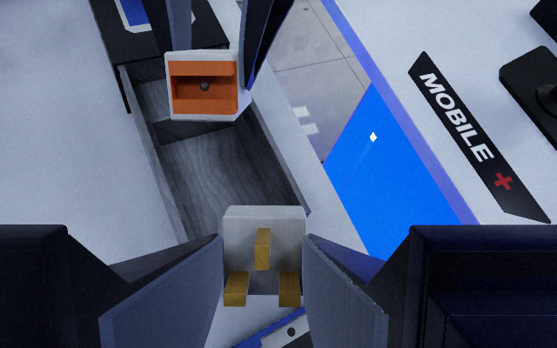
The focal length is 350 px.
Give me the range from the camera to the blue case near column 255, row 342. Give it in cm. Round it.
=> 18 cm.
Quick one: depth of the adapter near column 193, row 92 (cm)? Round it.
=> 14 cm.
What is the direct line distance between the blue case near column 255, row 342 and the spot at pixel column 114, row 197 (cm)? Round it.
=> 12 cm.
